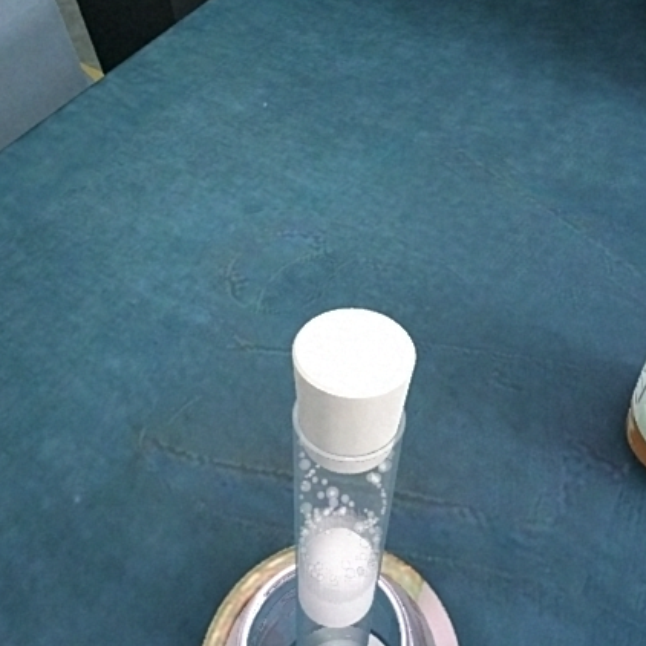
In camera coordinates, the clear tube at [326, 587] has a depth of 151 mm.
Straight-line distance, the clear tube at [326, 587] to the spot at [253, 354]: 230 mm.
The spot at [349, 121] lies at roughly 485 mm from the camera.
